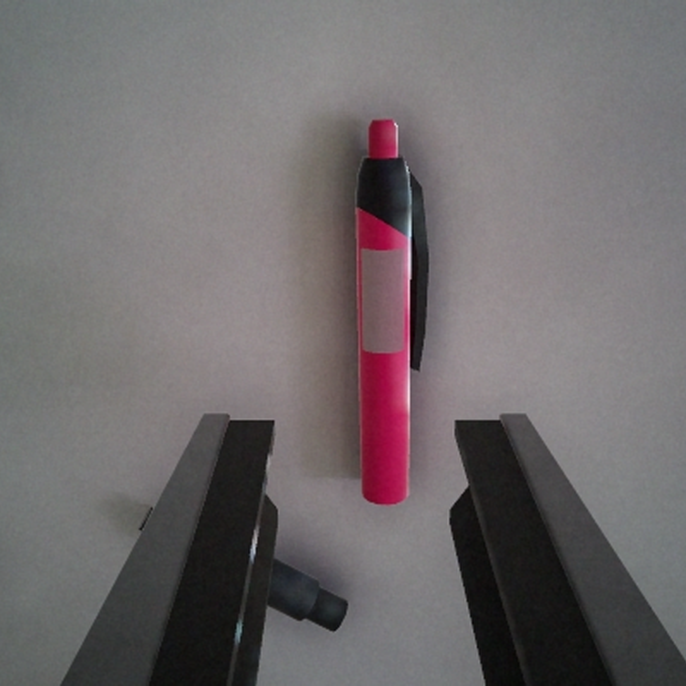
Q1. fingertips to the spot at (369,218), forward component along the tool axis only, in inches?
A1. 1.4

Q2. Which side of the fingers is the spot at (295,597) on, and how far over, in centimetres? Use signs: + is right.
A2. -1.5

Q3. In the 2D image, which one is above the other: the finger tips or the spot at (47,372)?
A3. The spot at (47,372)

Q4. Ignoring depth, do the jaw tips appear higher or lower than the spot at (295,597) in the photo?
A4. Higher

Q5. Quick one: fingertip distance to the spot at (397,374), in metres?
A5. 0.037

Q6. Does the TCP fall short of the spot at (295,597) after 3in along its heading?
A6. No

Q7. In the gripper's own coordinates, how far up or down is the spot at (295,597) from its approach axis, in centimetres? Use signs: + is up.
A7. -5.5

